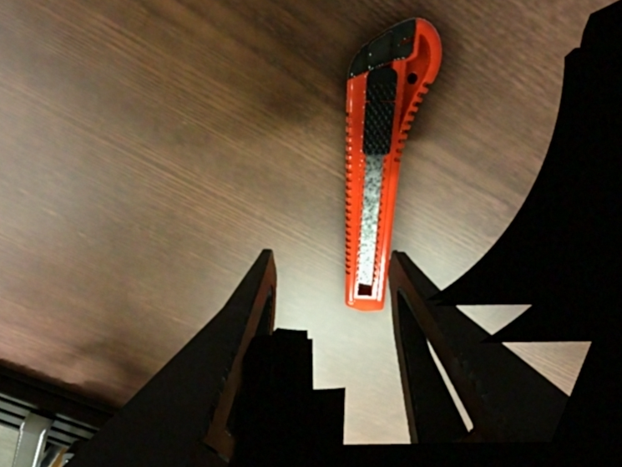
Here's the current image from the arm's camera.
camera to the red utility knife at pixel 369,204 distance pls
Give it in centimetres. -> 15.1 centimetres
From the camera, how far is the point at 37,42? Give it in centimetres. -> 13.9 centimetres
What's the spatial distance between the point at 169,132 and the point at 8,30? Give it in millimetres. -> 82 millimetres
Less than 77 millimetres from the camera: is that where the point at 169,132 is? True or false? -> False
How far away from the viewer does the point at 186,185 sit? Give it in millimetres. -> 165 millimetres
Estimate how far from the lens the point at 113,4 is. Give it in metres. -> 0.129 metres
